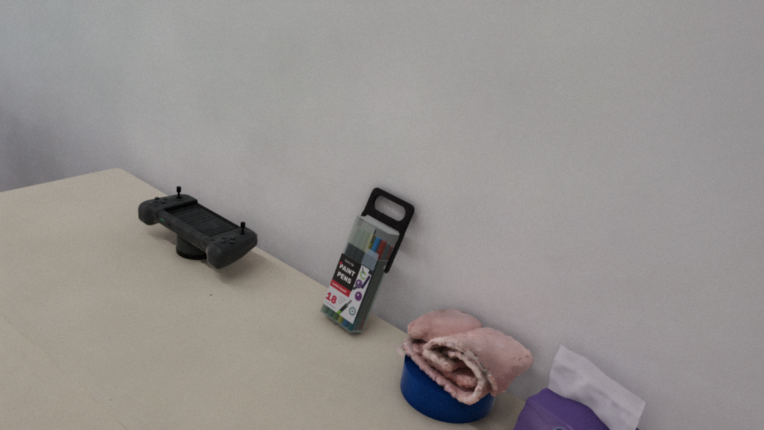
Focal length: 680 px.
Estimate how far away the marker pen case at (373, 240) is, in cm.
94.7
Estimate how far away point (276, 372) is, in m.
0.852
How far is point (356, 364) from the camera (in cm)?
89.0
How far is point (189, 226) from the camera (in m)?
1.055
